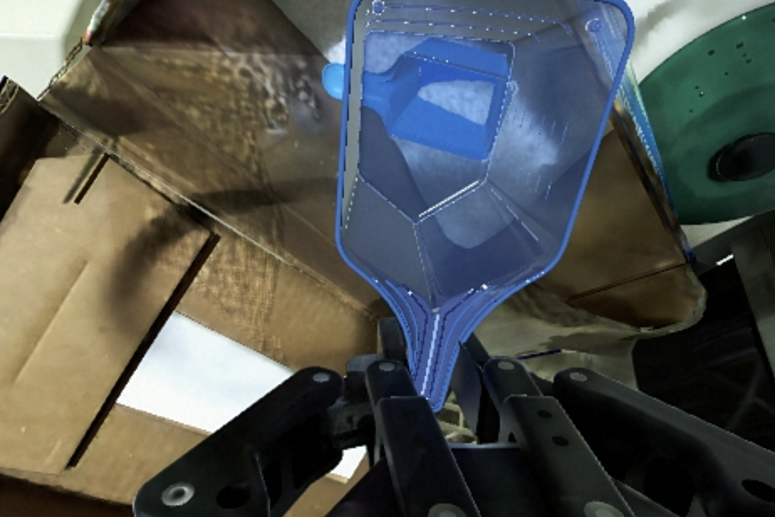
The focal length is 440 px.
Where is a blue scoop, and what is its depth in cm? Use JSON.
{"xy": [435, 153], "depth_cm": 17.5}
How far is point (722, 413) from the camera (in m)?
1.58
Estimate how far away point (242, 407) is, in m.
0.24
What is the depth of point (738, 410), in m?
1.52
